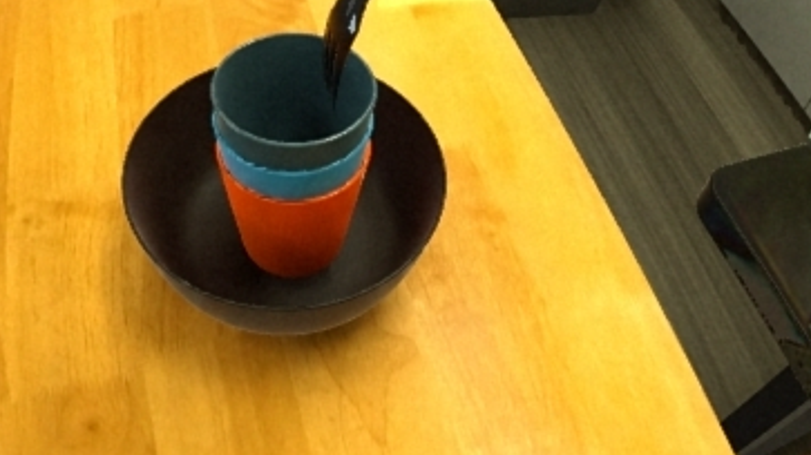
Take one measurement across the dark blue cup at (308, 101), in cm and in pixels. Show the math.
Physical size ≈ 7.5 cm
Edges: (212, 101), (375, 101)
Size in the image = 375 - 212 = 163 px
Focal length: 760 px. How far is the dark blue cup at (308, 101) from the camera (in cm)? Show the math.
Distance from the camera = focal length * physical size / size in the image = 760 * 7.5 / 163 = 35.0 cm
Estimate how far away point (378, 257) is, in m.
0.43
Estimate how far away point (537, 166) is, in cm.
50.2
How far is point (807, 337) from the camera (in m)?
0.37
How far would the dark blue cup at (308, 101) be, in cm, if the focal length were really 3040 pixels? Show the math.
Distance from the camera = focal length * physical size / size in the image = 3040 * 7.5 / 163 = 139.9 cm
